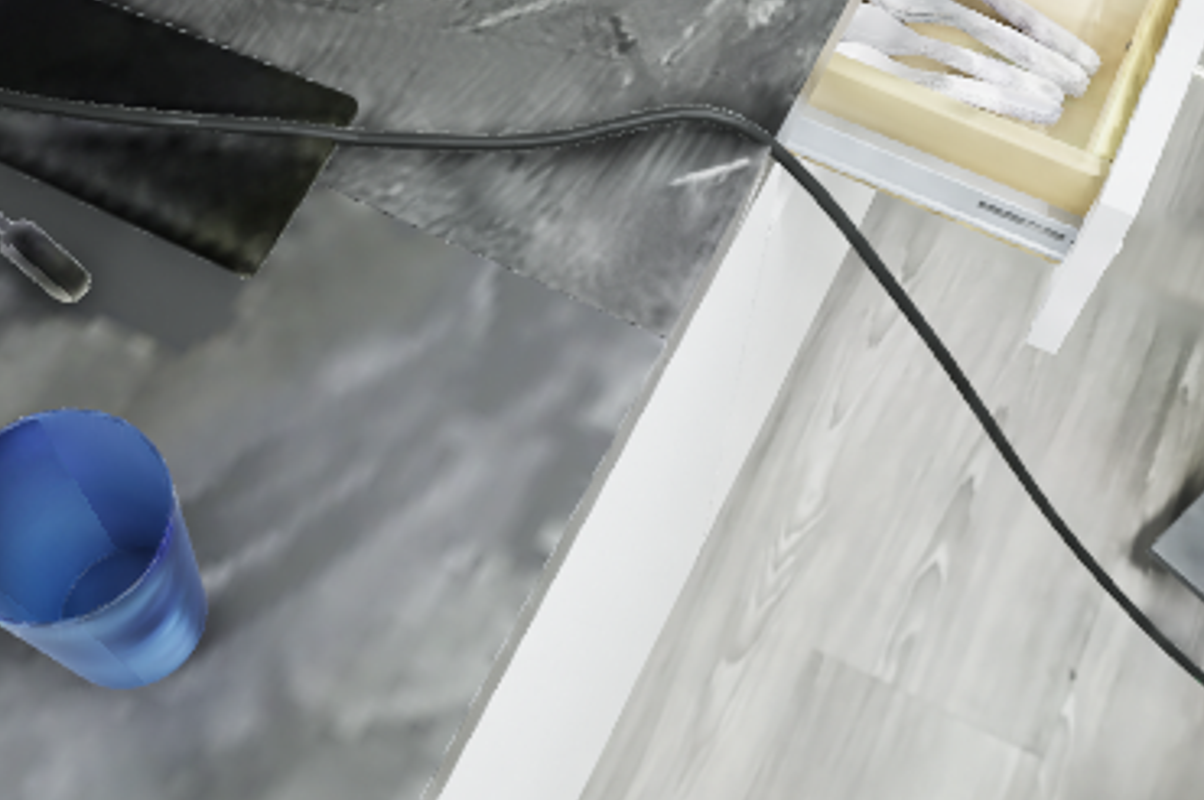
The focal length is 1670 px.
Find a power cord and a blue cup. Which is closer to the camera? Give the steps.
Power cord: pixel (151, 121), depth ≈ 77.1 cm
Blue cup: pixel (63, 502), depth ≈ 64.0 cm
Comparison: 64.0 < 77.1
Answer: blue cup
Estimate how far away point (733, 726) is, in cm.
152.1
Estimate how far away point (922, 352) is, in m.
1.707
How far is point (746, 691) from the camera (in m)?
1.537
